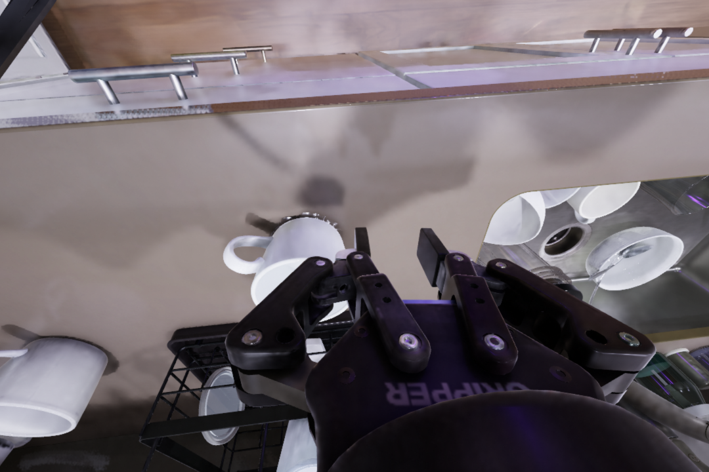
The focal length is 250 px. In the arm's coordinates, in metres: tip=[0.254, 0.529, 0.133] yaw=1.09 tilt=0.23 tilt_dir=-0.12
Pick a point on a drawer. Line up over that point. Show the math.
Drawer: at (298, 70)
Going straight down, the gripper lands at: (372, 183)
Error right in the picture ≈ -0.089 m
Error up in the picture ≈ 0.058 m
Picture right, in the arm's axes = (cos(yaw), sin(yaw)) = (cos(1.09), sin(1.09)) = (0.462, 0.887)
Picture up, in the arm's axes = (-sin(yaw), cos(yaw)) = (-0.887, 0.462)
Move = error right × picture right + error up × picture up = -0.089 × (0.462, 0.887) + 0.058 × (-0.887, 0.462) = (-0.093, -0.052) m
Goal = tip + move = (0.254, 0.529) + (-0.093, -0.052) = (0.161, 0.477) m
Length of the move = √((-0.093)² + (-0.052)²) = 0.107 m
Lined up before the move (within 0.02 m)? 0.107 ≥ 0.02, so no
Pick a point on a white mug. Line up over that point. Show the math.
White mug: at (12, 403)
Going straight down, the gripper lands at: (372, 183)
Error right in the picture ≈ -0.378 m
Error up in the picture ≈ -0.204 m
Picture right, in the arm's axes = (cos(yaw), sin(yaw)) = (cos(1.09), sin(1.09)) = (0.462, 0.887)
Picture up, in the arm's axes = (-sin(yaw), cos(yaw)) = (-0.887, 0.462)
Move = error right × picture right + error up × picture up = -0.378 × (0.462, 0.887) + (-0.204) × (-0.887, 0.462) = (0.006, -0.430) m
Goal = tip + move = (0.254, 0.529) + (0.006, -0.430) = (0.260, 0.099) m
Length of the move = √(0.006² + (-0.430)²) = 0.430 m
Lined up before the move (within 0.02 m)? 0.430 ≥ 0.02, so no
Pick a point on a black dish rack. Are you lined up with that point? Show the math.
Black dish rack: at (199, 350)
Going straight down, the gripper lands at: (372, 183)
Error right in the picture ≈ -0.237 m
Error up in the picture ≈ -0.263 m
Picture right, in the arm's axes = (cos(yaw), sin(yaw)) = (cos(1.09), sin(1.09)) = (0.462, 0.887)
Picture up, in the arm's axes = (-sin(yaw), cos(yaw)) = (-0.887, 0.462)
Move = error right × picture right + error up × picture up = -0.237 × (0.462, 0.887) + (-0.263) × (-0.887, 0.462) = (0.124, -0.332) m
Goal = tip + move = (0.254, 0.529) + (0.124, -0.332) = (0.378, 0.197) m
Length of the move = √(0.124² + (-0.332)²) = 0.354 m
Lined up (within 0.02 m)? 0.354 ≥ 0.02, so no
